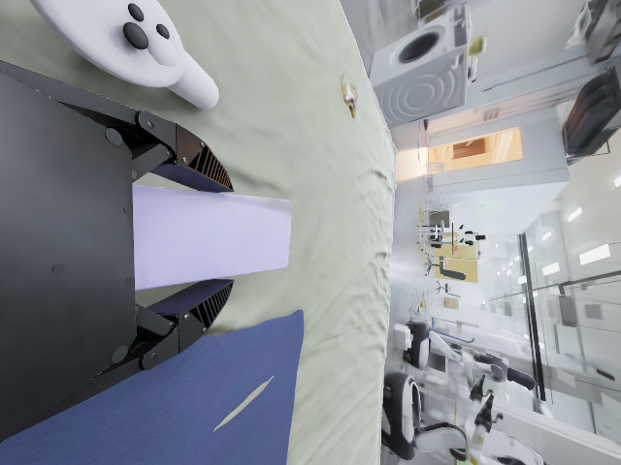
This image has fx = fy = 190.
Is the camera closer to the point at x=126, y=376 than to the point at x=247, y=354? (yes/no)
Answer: yes
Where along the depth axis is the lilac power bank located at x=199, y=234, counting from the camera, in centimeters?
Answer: 14.7 centimeters
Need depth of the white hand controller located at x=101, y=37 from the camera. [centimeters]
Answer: 12.0 centimeters
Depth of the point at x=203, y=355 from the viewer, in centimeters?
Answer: 21.5 centimeters
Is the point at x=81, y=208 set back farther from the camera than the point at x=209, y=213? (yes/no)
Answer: no
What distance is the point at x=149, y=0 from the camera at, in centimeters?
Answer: 13.1 centimeters
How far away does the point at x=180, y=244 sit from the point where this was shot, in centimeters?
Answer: 13.7 centimeters
